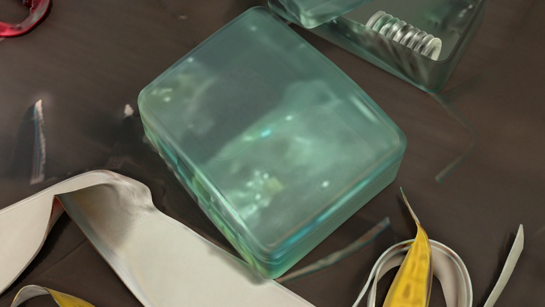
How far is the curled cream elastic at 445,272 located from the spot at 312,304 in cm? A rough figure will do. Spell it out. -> six centimetres
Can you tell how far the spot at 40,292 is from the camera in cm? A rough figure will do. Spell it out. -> thirty-five centimetres
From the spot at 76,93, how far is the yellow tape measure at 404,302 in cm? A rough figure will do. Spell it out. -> twenty-two centimetres
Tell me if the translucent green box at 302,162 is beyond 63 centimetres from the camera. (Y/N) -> N
